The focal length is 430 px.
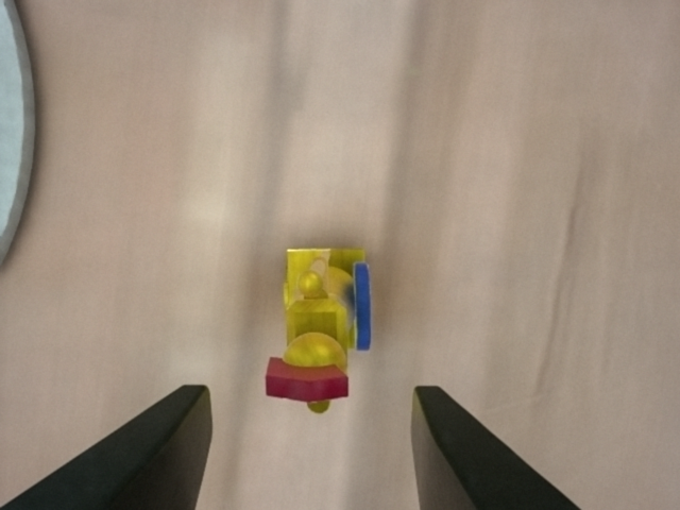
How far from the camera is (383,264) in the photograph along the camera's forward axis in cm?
15.8

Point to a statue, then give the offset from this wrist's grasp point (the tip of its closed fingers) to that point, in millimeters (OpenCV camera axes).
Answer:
(334,312), offset (4, -17, 8)

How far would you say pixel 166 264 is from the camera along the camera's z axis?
6.24 inches

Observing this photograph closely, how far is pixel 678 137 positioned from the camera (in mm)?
155

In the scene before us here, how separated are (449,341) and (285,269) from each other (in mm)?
68

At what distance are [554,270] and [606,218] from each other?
0.088 feet

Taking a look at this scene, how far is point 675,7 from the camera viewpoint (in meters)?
0.152

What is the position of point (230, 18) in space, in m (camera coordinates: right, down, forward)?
(-0.039, -0.085, 0.153)

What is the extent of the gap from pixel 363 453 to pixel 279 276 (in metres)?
0.075

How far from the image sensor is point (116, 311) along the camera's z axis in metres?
0.160

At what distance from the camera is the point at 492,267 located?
15.8cm

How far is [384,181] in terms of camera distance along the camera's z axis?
0.513ft

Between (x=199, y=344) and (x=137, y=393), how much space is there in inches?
1.20

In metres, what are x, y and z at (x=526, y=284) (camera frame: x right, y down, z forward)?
(0.070, 0.011, 0.159)

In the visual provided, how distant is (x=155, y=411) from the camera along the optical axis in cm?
6.1
